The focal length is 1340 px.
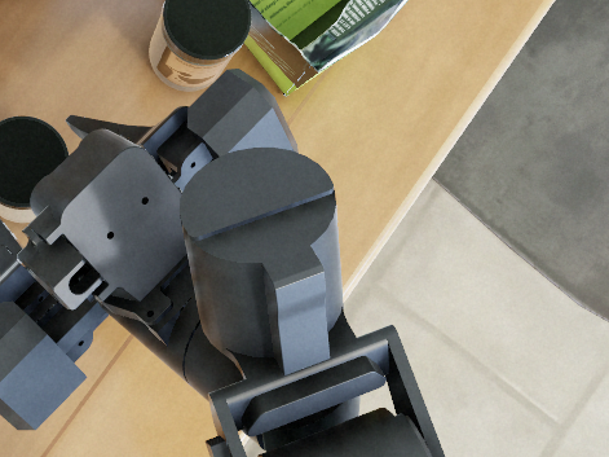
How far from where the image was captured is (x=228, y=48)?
2.195 ft

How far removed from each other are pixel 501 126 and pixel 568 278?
0.213 meters

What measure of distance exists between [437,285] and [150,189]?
118.3 cm

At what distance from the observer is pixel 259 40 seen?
0.726 metres

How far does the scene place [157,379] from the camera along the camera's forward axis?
73.7 centimetres

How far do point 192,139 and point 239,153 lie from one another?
0.361 feet

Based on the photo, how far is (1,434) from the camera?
71.7 centimetres

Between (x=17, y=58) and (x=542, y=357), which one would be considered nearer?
(x=17, y=58)

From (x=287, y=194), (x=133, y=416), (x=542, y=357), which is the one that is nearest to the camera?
(x=287, y=194)

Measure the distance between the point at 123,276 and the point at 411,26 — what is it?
1.002 feet

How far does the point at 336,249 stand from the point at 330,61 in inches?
8.04

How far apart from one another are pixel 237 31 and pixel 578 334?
115.4cm

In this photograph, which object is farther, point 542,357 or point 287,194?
point 542,357

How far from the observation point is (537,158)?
68.35 inches

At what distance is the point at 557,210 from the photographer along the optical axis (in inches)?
68.33

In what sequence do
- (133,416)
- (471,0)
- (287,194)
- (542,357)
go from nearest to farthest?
1. (287,194)
2. (133,416)
3. (471,0)
4. (542,357)

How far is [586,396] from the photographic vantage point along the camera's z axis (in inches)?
68.03

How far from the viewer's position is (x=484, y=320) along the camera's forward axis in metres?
1.709

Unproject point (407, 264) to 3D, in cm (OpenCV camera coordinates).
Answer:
(13.0, 4.6, 169.5)

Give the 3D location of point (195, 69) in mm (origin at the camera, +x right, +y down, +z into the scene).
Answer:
(-56, -82, 692)

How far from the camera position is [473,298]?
170.9 cm

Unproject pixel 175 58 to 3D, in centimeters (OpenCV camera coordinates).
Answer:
(-6.6, -8.7, 68.8)

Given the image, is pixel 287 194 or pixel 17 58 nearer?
pixel 287 194
